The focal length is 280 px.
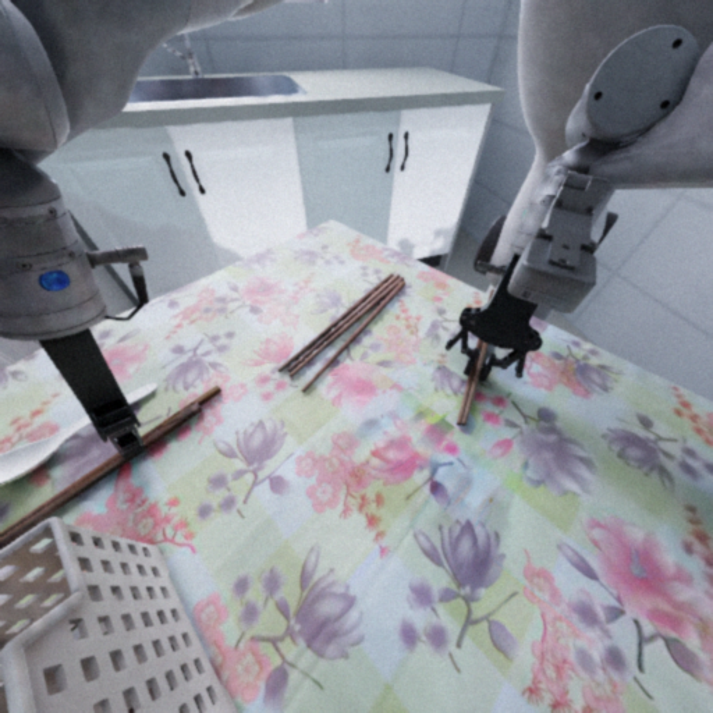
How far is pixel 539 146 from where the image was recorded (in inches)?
13.92

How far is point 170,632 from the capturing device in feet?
0.59

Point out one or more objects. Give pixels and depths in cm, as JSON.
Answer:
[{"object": "brown chopstick", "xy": [61, 503], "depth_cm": 25.8}, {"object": "white spoon", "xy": [11, 467], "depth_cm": 27.7}]

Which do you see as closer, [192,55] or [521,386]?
[521,386]

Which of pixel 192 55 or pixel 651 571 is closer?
pixel 651 571

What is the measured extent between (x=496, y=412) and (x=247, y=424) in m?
0.29

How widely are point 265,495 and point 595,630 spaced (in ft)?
0.94

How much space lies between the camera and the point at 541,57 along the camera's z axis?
0.29 metres

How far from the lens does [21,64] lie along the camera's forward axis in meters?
0.12

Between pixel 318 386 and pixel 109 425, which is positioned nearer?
pixel 109 425

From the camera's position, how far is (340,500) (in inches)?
10.53

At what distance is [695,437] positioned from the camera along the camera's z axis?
0.31 meters

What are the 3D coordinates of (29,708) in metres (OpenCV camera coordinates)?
(-0.105, 0.113, 0.090)

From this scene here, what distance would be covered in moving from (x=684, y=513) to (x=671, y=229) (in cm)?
126.9

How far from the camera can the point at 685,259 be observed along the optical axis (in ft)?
3.27

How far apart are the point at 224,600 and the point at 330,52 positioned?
6.383 ft

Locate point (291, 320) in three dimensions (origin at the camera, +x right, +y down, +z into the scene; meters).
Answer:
(-0.097, -0.053, 0.423)

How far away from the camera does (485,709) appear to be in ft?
0.62
